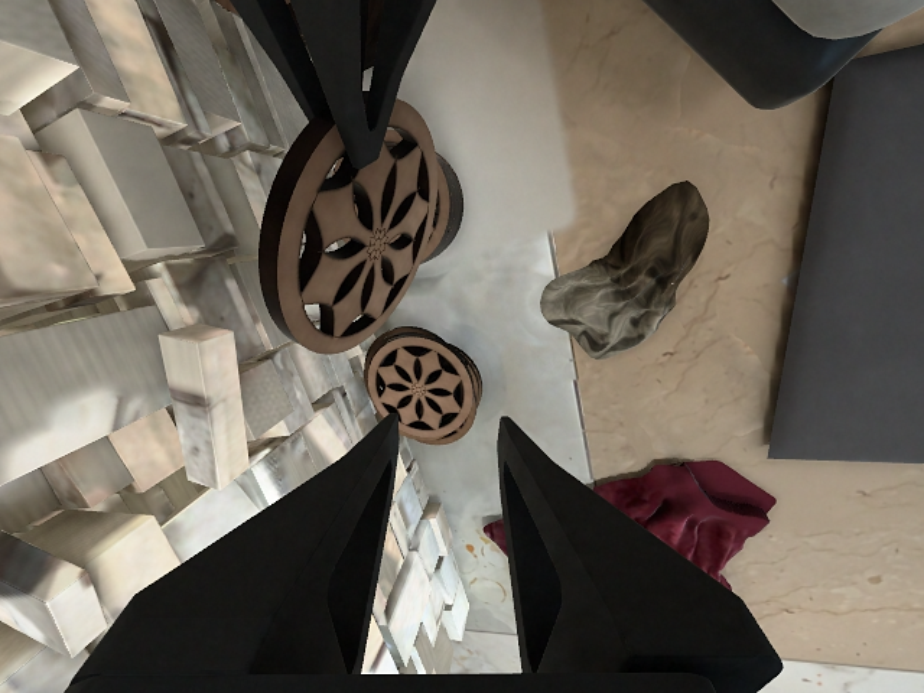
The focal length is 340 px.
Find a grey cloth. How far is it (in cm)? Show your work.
Position in the image: (667, 243)
Endpoints: (613, 244), (669, 311)
Size in the image = sqrt((669 - 613)^2 + (311 - 244)^2) = 87 px
True size: about 10.2 cm
Depth = focal length * true size / size in the image = 340 * 10.2 / 87 = 39.9 cm
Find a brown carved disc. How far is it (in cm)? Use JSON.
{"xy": [315, 207], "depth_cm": 13.4}
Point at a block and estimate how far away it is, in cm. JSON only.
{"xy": [181, 136], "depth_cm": 26.8}
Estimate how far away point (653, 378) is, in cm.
42.7
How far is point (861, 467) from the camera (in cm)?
40.4
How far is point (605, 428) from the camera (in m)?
0.463
